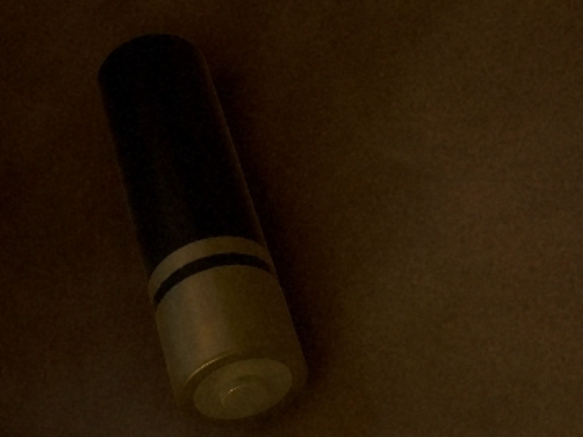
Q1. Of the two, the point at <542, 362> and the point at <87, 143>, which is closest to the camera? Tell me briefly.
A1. The point at <542, 362>.

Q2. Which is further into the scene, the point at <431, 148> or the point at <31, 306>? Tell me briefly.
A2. The point at <31, 306> is deeper.

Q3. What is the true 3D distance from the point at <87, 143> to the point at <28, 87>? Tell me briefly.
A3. Approximately 1.9 cm.

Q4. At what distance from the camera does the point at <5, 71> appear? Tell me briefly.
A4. Approximately 20.8 cm.

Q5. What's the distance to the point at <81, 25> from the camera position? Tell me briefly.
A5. Maybe 20.2 cm.

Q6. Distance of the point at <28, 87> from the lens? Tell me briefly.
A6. Roughly 20.3 cm.

